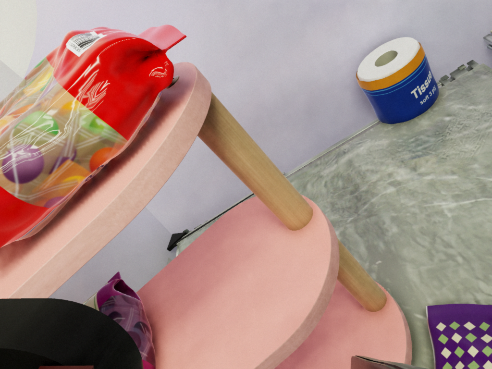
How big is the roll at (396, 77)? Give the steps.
Physical span ≈ 13.3 cm
Edges: (380, 45), (416, 117)
Span in pixels = √((416 − 380)² + (117 − 45)²) = 80 px
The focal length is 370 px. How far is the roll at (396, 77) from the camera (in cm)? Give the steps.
Distance from the camera = focal length × physical span ÷ span in pixels = 370 × 13.3 ÷ 80 = 61.5 cm
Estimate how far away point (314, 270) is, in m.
0.294
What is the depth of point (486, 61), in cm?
67.1
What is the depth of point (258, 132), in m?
0.742
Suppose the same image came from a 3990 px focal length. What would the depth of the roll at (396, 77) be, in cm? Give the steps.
Distance from the camera = focal length × physical span ÷ span in pixels = 3990 × 13.3 ÷ 80 = 663.3 cm
